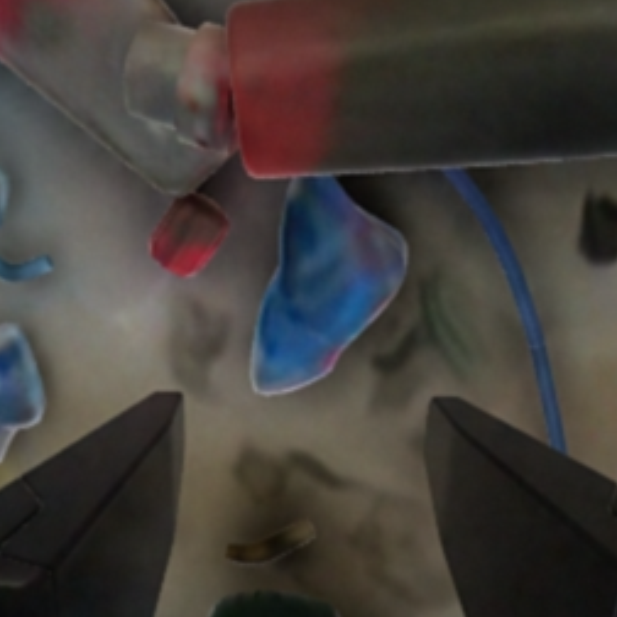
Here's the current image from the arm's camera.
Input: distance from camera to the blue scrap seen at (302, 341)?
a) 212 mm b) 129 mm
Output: b)
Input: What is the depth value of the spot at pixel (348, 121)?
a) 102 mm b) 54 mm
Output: a)
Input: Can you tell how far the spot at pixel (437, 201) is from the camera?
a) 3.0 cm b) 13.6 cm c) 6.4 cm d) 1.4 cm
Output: b)
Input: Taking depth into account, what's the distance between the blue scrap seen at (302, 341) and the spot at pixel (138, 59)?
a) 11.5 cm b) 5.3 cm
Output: b)
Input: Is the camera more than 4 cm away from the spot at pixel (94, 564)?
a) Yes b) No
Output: a)
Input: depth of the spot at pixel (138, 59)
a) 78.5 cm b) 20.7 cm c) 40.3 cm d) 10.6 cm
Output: d)
